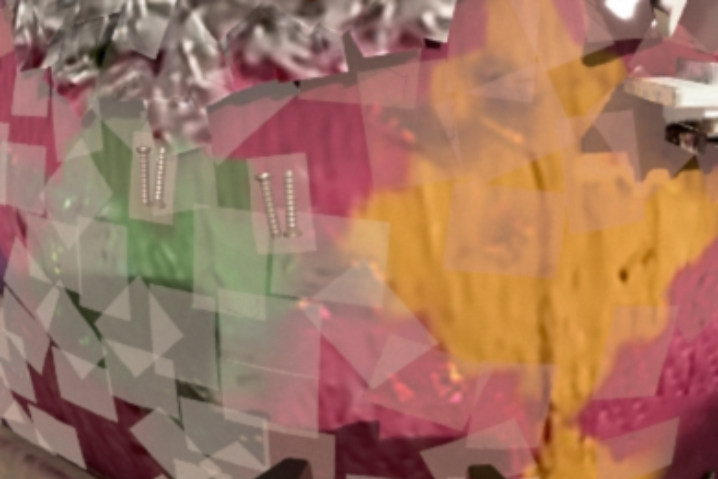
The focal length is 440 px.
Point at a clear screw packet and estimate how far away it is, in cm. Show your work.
Position in the image: (277, 231)
Edges: (275, 155), (286, 252)
Size in pixels = √((286 - 275)² + (252 - 155)²) = 98 px
True size ≈ 2.3 cm
Depth = focal length · true size / size in pixels = 440 · 2.3 / 98 = 10.3 cm
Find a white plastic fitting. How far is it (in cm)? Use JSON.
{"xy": [707, 100], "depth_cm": 7.8}
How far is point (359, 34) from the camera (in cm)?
9.0
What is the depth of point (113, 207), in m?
0.102
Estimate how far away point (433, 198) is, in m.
0.102
